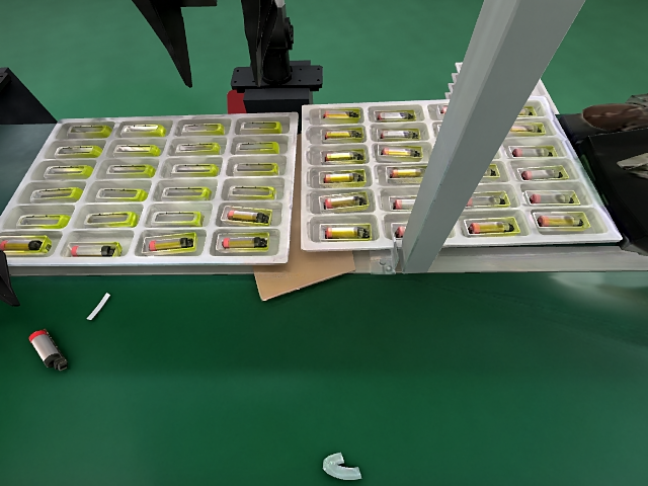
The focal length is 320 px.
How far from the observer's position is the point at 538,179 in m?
0.51

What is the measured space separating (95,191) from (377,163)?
478mm

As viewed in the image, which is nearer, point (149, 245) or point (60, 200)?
point (149, 245)

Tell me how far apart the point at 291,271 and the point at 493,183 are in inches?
13.84

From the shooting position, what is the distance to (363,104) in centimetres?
61.2

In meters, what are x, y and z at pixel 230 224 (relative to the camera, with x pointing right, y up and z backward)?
(-0.148, 0.030, -0.501)

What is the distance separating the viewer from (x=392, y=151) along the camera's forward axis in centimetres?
54.9

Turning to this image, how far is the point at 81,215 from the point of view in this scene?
0.51 m

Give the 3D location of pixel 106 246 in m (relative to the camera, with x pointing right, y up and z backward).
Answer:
(-0.322, -0.005, -0.471)

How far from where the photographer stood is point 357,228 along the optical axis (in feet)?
1.54

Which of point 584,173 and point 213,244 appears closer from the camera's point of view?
point 213,244

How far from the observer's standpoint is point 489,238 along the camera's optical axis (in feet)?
1.51

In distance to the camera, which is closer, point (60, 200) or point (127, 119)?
point (60, 200)

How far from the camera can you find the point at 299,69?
2.319ft

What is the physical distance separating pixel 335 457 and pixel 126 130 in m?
0.66

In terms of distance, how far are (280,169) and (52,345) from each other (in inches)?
16.23

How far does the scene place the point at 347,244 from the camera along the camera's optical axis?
460mm
